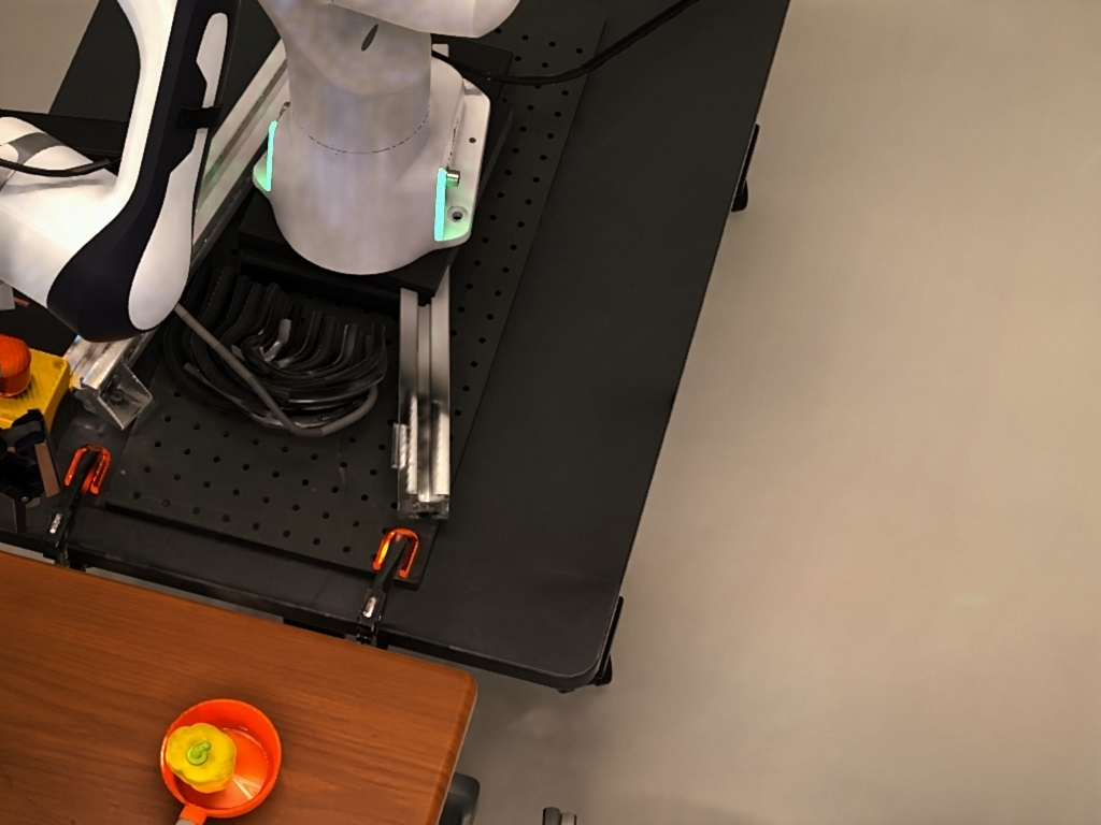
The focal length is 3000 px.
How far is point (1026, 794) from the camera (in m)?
2.915
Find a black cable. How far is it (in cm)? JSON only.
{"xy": [203, 360], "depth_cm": 239.5}
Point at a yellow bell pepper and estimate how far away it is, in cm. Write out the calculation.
Location: (186, 752)
Edges: (171, 733), (233, 778)
Size in pixels = √((233 - 171)² + (778 - 733)²) = 77 px
True size ≈ 5.6 cm
Distance = focal length · true size / size in pixels = 3000 · 5.6 / 77 = 218.2 cm
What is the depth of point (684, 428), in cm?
311.6
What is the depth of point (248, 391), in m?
2.382
